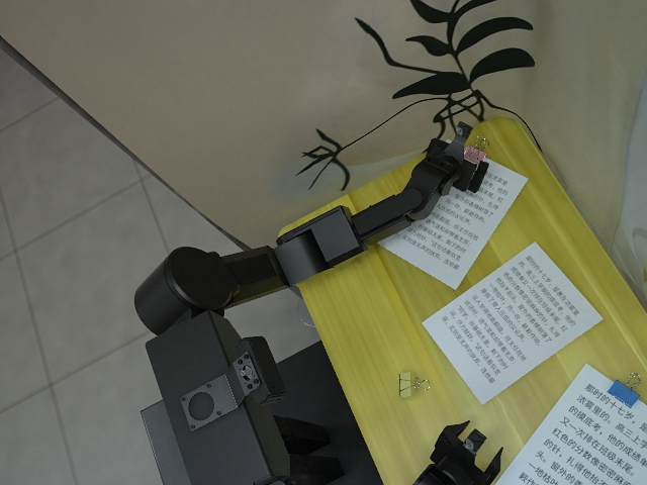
Operator: Estimate the true distance between the white document at (500,337) and the yellow binder clip at (405,389).
Options: 8.7 inches | 2.1 inches | 4.3 inches
Robot: 8.7 inches
Operator: Report the depth value at the blue binder clip at (629,399).
Options: 26.6 inches | 48.9 inches | 7.8 inches | 14.4 inches
Robot: 48.9 inches
Operator: What's the range from the camera to the white document at (500,337)?
Options: 27.3 inches | 53.1 inches
Robot: 53.1 inches
Operator: What's the distance from my viewpoint to the spot at (640,150)?
Options: 136.1 inches | 35.4 inches | 69.5 inches
Robot: 35.4 inches
Operator: hey which is further back, the spot at (548,232) or the spot at (179,468)
Options: the spot at (548,232) | the spot at (179,468)
Robot: the spot at (548,232)
Operator: Can you tell how far the spot at (236,72) is from the camera?
Options: 9.1 inches | 24.7 inches | 40.7 inches | 15.0 inches
Robot: 40.7 inches
